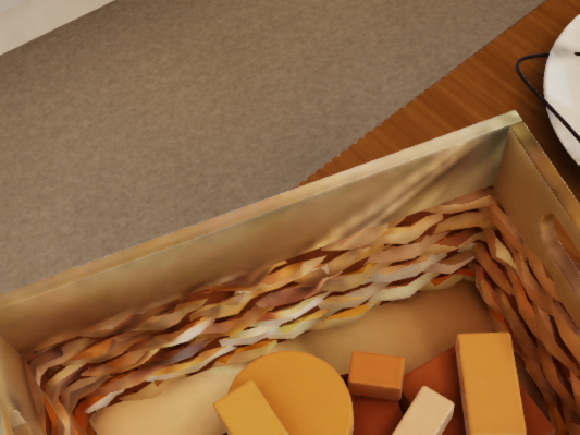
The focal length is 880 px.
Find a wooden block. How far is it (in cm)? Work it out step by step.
Position in the image: (484, 383)
Edges: (460, 388), (517, 381)
Size in the image = √((517 − 460)² + (388 − 381)²) = 57 px
Actual size ≈ 3.1 cm
Distance = focal length × actual size / size in the image = 880 × 3.1 / 57 = 47.9 cm
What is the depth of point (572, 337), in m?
0.471
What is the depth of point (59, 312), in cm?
47.5
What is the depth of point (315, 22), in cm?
176.7
